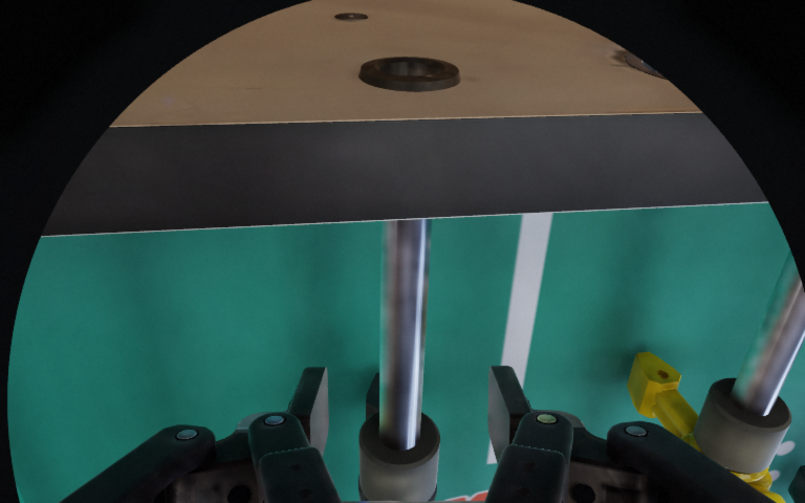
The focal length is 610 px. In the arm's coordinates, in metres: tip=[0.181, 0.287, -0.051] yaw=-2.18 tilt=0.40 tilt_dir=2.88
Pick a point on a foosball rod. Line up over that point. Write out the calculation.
Foosball rod: at (412, 452)
Spot straight below the gripper: (400, 353)
Offset right in the picture ≈ 0.004 m
Offset up in the picture ≈ -0.047 m
Picture right, in the arm's axes = (cos(yaw), sin(yaw)) = (cos(-2.18), sin(-2.18)) = (-0.572, -0.820)
Picture up, in the arm's axes = (-sin(yaw), cos(yaw)) = (0.820, -0.572)
Move = offset right × picture right + offset up × picture up = 0.004 × (-0.572, -0.820) + (-0.047) × (0.820, -0.572) = (-0.041, 0.024) m
New position = tip + move = (0.181, 0.287) + (-0.041, 0.024) = (0.140, 0.311) m
Length of the move = √((-0.041)² + 0.024²) = 0.048 m
Lined up to begin with (within 0.02 m)? 0.048 ≥ 0.02, so no
